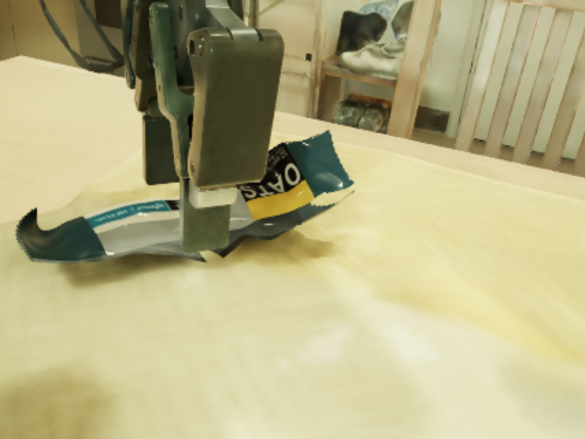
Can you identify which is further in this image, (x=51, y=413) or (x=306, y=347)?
(x=306, y=347)

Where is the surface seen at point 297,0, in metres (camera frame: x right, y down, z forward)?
(0.019, -0.743, 1.973)

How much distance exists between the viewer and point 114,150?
41.8cm

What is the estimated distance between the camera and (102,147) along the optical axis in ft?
1.379

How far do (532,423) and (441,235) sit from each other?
128mm

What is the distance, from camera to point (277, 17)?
6.653ft

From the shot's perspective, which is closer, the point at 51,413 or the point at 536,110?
the point at 51,413

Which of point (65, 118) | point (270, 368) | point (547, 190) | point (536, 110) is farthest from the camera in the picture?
point (536, 110)

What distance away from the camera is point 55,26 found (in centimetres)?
30.1

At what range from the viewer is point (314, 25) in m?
1.989

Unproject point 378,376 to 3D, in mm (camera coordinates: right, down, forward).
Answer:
(33, 61, 224)

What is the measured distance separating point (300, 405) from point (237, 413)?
23mm

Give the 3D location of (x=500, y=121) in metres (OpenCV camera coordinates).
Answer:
(0.329, -0.155, 0.909)

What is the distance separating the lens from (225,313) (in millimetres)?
251

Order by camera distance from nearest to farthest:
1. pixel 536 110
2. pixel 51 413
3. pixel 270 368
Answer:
pixel 51 413
pixel 270 368
pixel 536 110

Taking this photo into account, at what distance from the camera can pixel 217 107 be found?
0.197 metres

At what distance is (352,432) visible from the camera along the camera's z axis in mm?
200

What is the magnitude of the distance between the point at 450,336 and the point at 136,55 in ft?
0.609

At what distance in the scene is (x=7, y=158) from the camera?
395 millimetres

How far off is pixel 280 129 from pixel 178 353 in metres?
0.277

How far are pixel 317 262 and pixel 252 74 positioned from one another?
12.3 cm

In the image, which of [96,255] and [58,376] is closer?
[58,376]

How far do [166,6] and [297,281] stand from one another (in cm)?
13.2
